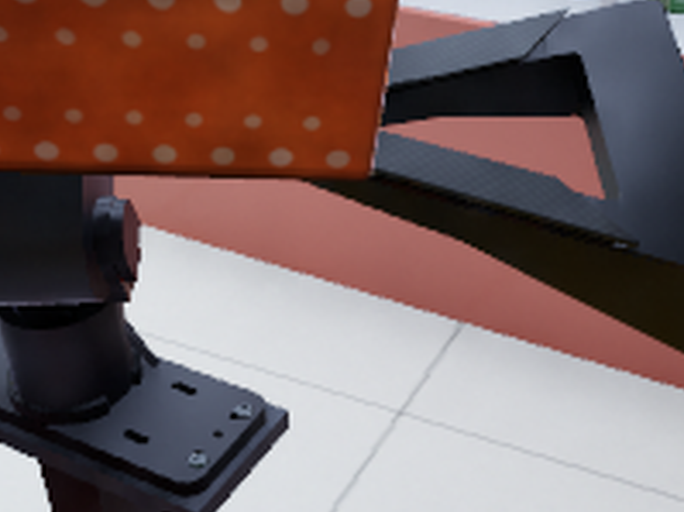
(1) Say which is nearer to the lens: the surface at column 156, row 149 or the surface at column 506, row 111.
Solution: The surface at column 156, row 149 is closer.
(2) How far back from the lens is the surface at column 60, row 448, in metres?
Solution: The depth is 0.600 metres.
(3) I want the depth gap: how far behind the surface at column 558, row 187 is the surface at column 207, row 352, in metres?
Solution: 1.686 metres, approximately.
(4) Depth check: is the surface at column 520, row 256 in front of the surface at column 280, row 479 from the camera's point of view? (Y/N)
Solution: Y.
